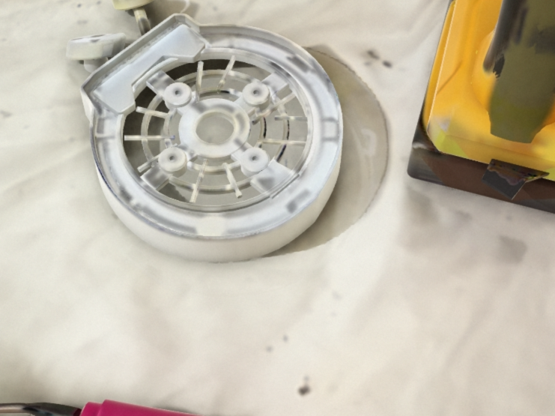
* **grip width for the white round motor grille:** 11.8 centimetres
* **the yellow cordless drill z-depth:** 43.2 centimetres
